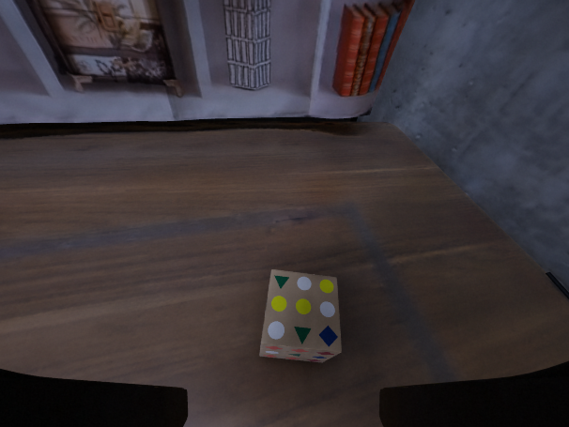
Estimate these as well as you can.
Q: Which one is less far from the gripper tips: the wooden cube at (301, 325) or the spot at (177, 315)?
A: wooden cube at (301, 325)
Q: to reach the spot at (190, 266) the gripper should move how much each direction in its frame
[cm] No need to be exact. Digits only. Use signs: + is right and up and forward.
A: (-10, 1, 15)
Q: Is the spot at (361, 360) beyond where the jaws end up after a 5 cm advance along their pointing direction? (Y/N)
A: Y
Q: pointing line of jaws within 4 cm of the spot at (361, 360)
(Y/N)
A: N
